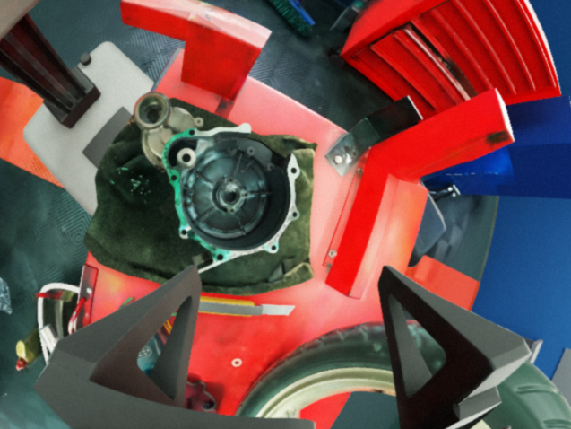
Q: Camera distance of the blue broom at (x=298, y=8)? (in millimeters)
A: 953
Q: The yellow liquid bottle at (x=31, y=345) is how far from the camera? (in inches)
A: 23
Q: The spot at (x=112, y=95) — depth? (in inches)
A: 25
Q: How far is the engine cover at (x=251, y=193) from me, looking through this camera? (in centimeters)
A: 36
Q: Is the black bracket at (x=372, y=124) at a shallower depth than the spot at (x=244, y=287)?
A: no
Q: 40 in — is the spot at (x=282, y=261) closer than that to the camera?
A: yes
